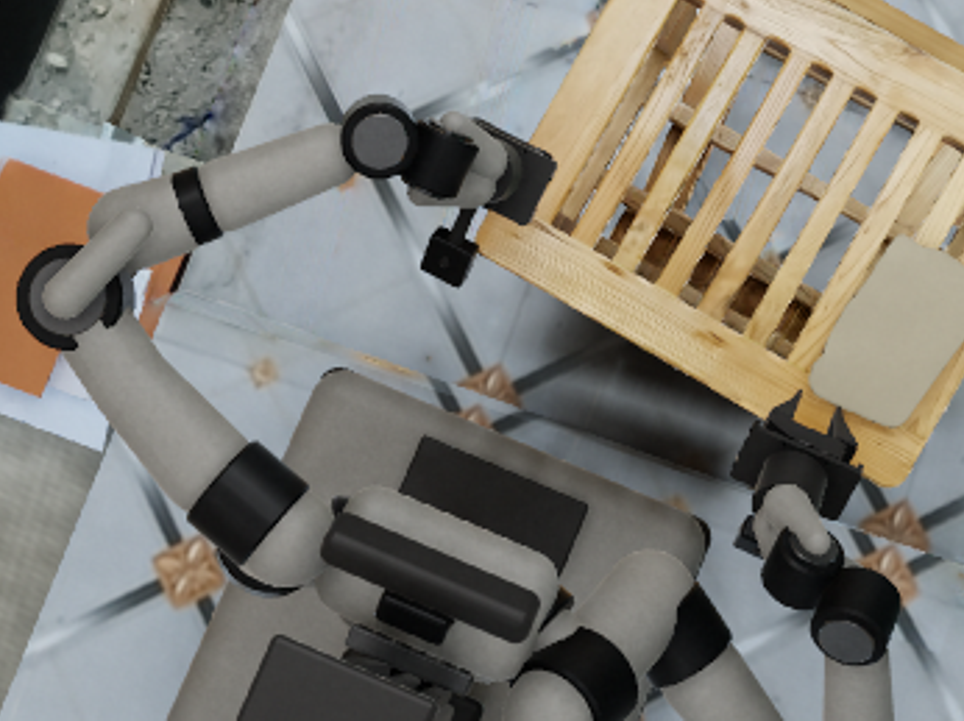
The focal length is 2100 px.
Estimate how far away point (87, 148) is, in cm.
258.8
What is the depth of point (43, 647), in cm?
246.9
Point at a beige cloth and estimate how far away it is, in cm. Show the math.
Pixel: (912, 315)
Opposite edges: (850, 302), (944, 368)
Span in the image = sqrt((944 - 850)**2 + (368 - 302)**2) = 115 px
Actual span ~ 10.7 cm
Depth = focal length * actual span / span in the image = 2100 * 10.7 / 115 = 195.4 cm
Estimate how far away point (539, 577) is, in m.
1.795
